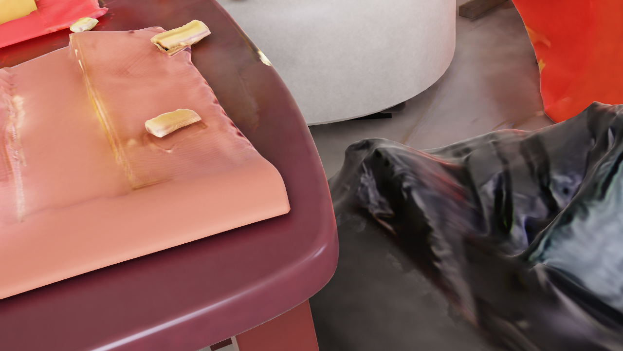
Q: Can you estimate how far the small pale yellow chunk @ (x=80, y=26) is from the pale yellow scrap @ (x=185, y=36)?
A: 3.9 inches
B: 7.9 inches
A: A
Q: What is the depth value of the spot at (x=336, y=299)?
A: 8.2 inches
B: 24.2 inches
C: 4.8 inches
D: 14.1 inches
A: B
Q: I need to know: is the spot at (x=299, y=37) over 30 inches from the camera?
A: No
B: Yes
A: B
Q: the depth at the small pale yellow chunk @ (x=80, y=26)?
A: 20.8 inches
B: 14.8 inches
A: A
Q: Length of the straight line joining the spot at (x=223, y=72) and the spot at (x=399, y=82)?
A: 26.9 inches
B: 106.5 inches
C: 53.5 inches
A: A
Q: Depth-wise, which is further back, the spot at (x=399, y=82) or the spot at (x=266, y=100)?
A: the spot at (x=399, y=82)
B: the spot at (x=266, y=100)
A: A
